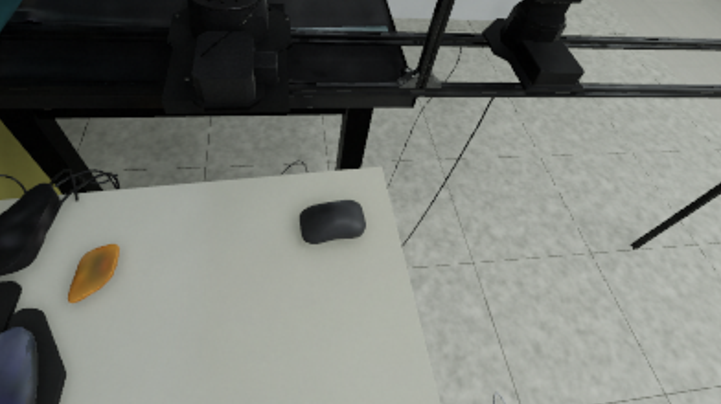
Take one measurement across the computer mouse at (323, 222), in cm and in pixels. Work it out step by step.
True size ≈ 8.7 cm
Opposite edges: (300, 226), (364, 216)
Size in pixels = √((364 - 300)² + (226 - 216)²) = 65 px
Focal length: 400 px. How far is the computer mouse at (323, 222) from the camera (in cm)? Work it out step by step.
Depth = focal length × true size / size in pixels = 400 × 8.7 / 65 = 53.5 cm
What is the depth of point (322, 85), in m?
0.678
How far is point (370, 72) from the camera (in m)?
0.736
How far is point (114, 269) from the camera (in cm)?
47.9
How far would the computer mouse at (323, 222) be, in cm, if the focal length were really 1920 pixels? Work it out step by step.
Depth = focal length × true size / size in pixels = 1920 × 8.7 / 65 = 257.0 cm
